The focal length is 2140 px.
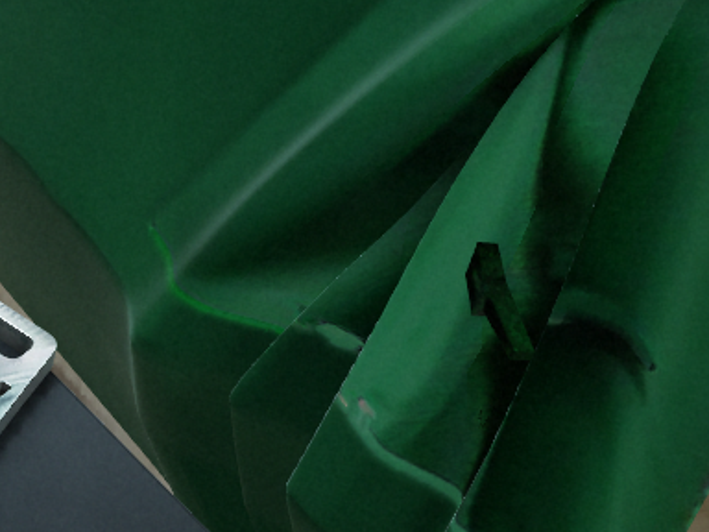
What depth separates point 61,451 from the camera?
1.505 m

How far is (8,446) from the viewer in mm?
1496

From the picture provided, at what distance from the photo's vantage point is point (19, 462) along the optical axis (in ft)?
4.878

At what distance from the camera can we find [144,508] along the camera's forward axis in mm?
1485

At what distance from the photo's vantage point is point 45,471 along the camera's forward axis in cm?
148.6
